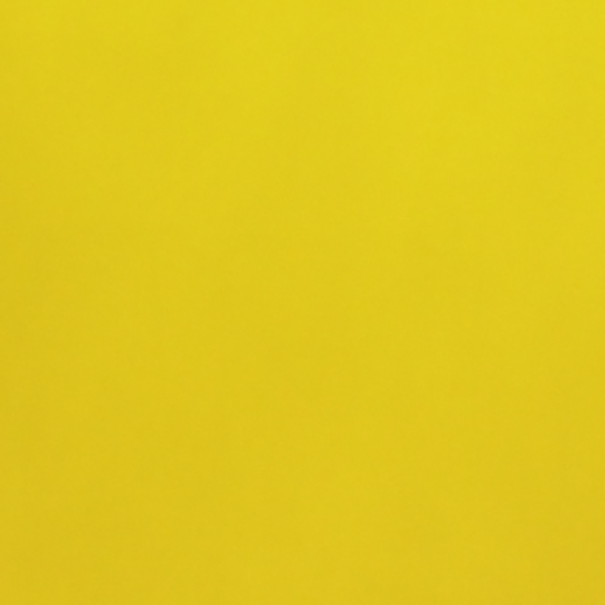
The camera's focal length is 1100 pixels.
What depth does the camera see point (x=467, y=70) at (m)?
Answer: ~0.117 metres
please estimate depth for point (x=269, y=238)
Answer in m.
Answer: ~0.112 metres
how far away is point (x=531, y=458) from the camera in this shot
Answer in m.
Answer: ~0.108 metres
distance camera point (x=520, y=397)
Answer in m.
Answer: ~0.109 metres
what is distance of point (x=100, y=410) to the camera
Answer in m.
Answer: ~0.107 metres
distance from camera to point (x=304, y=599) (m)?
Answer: ~0.104 metres
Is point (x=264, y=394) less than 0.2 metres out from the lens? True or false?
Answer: true
